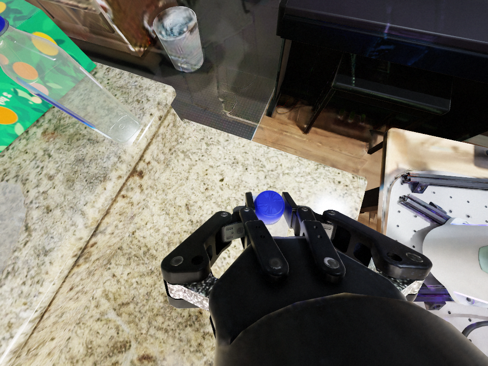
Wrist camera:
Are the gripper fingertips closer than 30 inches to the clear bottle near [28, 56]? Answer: Yes.
